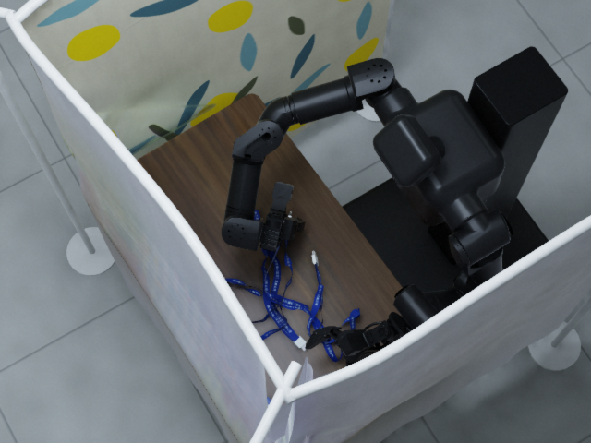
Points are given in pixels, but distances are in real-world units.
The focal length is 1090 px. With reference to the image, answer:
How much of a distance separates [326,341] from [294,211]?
39.3cm

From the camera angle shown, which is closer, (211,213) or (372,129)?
(211,213)

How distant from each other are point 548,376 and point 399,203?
0.786 m

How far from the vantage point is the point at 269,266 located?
120.30 inches

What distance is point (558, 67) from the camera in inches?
161.81

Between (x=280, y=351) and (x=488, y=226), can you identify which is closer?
(x=488, y=226)

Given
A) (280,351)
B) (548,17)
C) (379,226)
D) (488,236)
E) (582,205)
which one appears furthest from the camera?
(548,17)

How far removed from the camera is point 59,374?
3.701 meters

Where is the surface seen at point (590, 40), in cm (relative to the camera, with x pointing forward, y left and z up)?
(415.2, -112.2, 69.0)

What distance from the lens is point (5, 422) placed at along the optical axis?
11.957 feet

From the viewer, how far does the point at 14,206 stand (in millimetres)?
3920

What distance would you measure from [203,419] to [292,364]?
1673 mm

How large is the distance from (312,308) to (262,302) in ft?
0.458

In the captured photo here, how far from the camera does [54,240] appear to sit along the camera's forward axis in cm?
387.3

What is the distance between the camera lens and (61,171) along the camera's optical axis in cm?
396.8

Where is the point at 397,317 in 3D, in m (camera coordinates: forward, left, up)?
(2.717, -0.254, -0.238)

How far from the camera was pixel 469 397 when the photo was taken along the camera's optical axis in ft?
12.031
